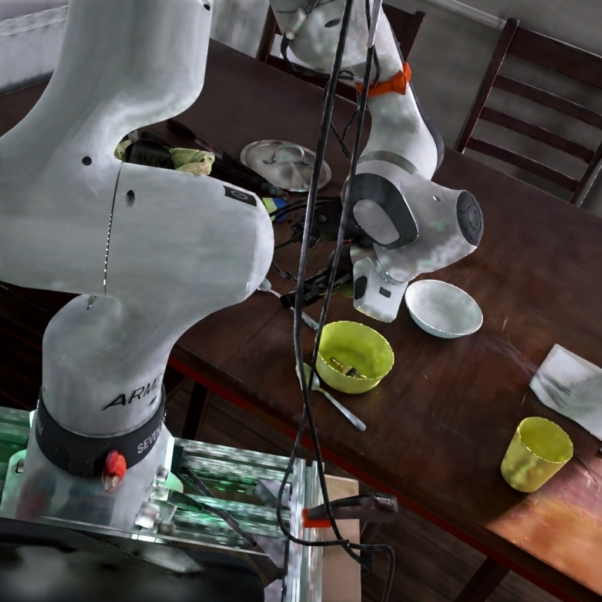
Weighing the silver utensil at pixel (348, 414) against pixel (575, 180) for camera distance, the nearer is the silver utensil at pixel (348, 414).
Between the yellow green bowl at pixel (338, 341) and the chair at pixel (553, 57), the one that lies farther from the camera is the chair.
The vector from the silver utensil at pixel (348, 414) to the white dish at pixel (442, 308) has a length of 0.3 meters.
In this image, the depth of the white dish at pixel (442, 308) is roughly 1.3 meters.
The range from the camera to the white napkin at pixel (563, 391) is 1.2 meters.
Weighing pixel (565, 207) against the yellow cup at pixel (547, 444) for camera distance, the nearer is the yellow cup at pixel (547, 444).
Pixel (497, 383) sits 1.2 meters from the camera.
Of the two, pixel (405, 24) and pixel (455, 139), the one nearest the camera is pixel (405, 24).
